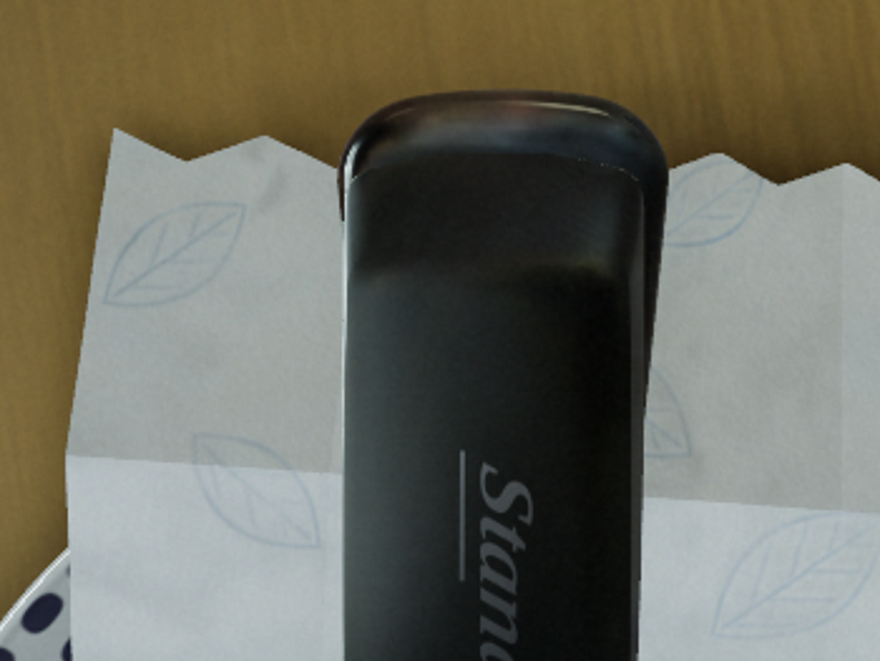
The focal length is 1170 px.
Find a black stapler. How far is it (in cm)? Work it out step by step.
Pixel: (509, 204)
Endpoints: (342, 513), (643, 513)
Apparent span = 643 - 342 = 301 px
Actual span ≈ 3.0 cm
Distance = focal length · actual span / apparent span = 1170 · 3.0 / 301 = 11.7 cm
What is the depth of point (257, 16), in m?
0.249
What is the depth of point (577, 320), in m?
0.112
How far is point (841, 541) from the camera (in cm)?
21.8
